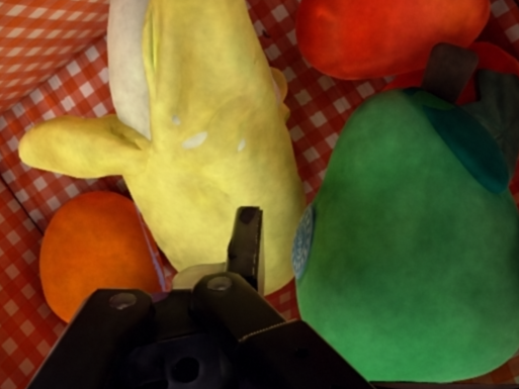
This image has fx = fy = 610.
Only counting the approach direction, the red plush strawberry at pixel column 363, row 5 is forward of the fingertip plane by 1 inch.
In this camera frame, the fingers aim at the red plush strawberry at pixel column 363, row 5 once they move up.
